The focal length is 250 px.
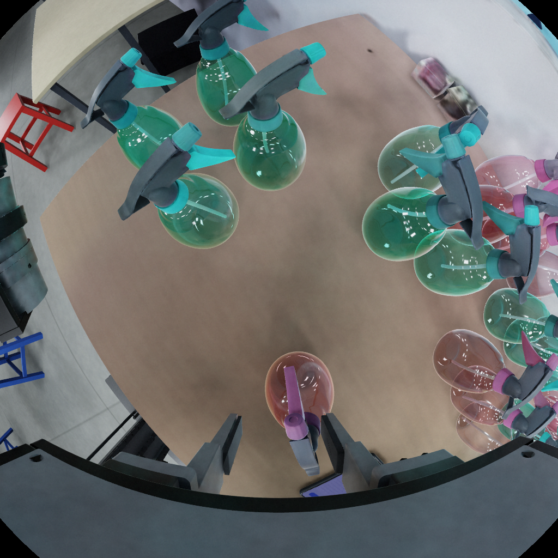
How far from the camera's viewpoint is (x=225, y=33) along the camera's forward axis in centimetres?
85.8

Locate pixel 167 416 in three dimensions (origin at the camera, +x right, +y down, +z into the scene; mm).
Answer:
(-188, 231, 354)

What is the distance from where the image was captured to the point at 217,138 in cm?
32.2

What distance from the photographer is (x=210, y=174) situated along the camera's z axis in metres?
0.326

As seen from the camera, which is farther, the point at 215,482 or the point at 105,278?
the point at 105,278

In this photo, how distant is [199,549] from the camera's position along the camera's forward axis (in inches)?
0.95

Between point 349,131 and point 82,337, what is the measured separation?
5.279ft

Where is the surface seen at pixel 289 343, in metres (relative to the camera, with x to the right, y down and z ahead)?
(0.015, 0.088, 0.339)

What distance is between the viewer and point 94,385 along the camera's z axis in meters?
1.168

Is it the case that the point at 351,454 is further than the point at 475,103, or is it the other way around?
the point at 475,103

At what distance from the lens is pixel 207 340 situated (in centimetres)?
34.2

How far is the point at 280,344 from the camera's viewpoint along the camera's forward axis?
0.340m

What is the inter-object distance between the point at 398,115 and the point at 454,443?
61.5 centimetres

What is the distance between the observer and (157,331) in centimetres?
34.4

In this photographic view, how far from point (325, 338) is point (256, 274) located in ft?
0.419

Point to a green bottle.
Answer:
(386, 224)

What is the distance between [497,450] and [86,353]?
5.521 feet

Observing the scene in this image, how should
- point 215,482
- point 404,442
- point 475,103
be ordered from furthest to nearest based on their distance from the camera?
point 404,442, point 475,103, point 215,482
